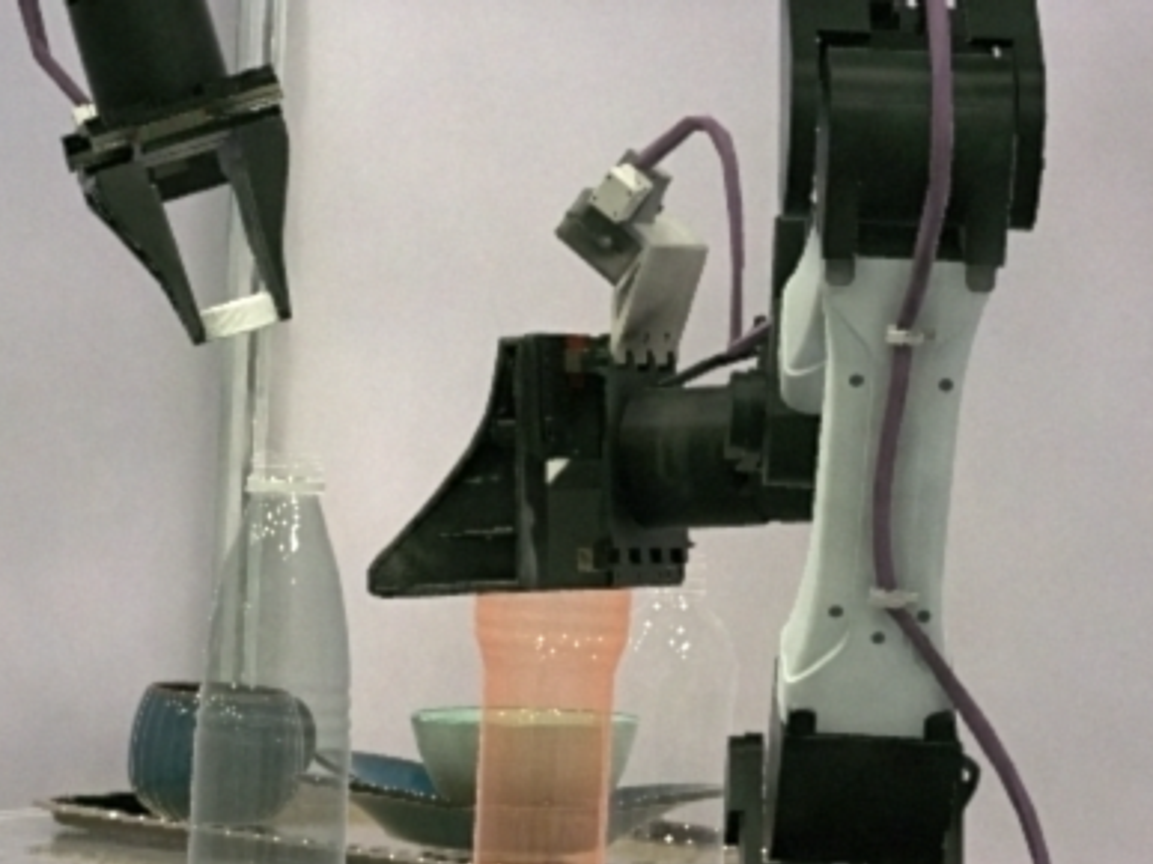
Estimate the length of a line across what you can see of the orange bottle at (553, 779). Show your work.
Actual span ≈ 5.5 cm
Edges: (477, 777), (607, 781)
Span in pixels = √((607 − 477)² + (781 − 777)²) = 130 px
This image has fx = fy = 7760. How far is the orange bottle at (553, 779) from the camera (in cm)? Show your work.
Depth = focal length × actual span ÷ span in pixels = 7760 × 5.5 ÷ 130 = 328.3 cm
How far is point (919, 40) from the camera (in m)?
2.80
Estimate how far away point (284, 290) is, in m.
3.18
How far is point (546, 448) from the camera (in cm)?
306.9
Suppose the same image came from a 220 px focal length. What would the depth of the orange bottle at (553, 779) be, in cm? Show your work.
Depth = focal length × actual span ÷ span in pixels = 220 × 5.5 ÷ 130 = 9.3 cm
